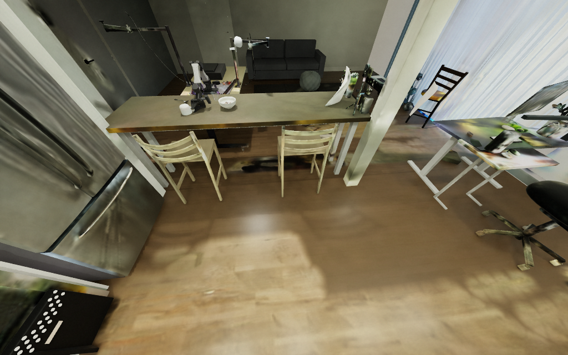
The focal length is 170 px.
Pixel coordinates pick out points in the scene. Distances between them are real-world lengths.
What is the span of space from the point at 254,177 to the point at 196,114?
3.327ft

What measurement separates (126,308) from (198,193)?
1137 millimetres

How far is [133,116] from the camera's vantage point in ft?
4.899

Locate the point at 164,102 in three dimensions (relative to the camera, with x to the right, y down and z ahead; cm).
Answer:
(-122.4, -77.0, 169.1)

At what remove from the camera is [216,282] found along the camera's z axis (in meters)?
1.431

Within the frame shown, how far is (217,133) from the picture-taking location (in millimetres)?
2922

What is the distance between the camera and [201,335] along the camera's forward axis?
1.208 meters

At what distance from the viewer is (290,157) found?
2.529 metres

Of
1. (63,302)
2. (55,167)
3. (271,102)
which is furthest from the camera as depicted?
(271,102)

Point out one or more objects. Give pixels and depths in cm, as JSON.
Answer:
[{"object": "wooden chair", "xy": [203, 150], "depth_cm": 165.7}, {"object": "black flat panel", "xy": [60, 330], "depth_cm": 99.8}]

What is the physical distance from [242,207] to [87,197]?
1.195 metres

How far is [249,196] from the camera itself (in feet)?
6.677

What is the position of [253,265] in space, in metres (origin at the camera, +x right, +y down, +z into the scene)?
(-0.283, 0.814, 1.520)

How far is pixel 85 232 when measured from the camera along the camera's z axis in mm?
1074

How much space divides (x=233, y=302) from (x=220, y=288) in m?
0.158

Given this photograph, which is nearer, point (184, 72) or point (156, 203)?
point (156, 203)

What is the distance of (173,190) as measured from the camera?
2.079 metres

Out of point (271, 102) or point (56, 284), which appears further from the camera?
point (271, 102)
